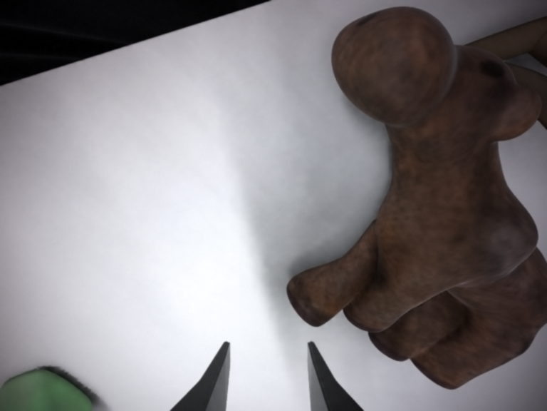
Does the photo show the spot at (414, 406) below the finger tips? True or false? True.
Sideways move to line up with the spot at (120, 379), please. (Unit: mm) From here, 146 mm to the left.
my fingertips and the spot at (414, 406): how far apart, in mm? Around 225 mm, I'd say.
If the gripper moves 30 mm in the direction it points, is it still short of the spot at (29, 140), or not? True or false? true
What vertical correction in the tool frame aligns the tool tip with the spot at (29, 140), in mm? About 108 mm up.
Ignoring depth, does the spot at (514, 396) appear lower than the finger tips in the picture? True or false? True.
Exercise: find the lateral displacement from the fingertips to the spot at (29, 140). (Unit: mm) Just about 147 mm to the left.
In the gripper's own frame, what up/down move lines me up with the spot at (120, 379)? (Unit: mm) Go 107 mm down.
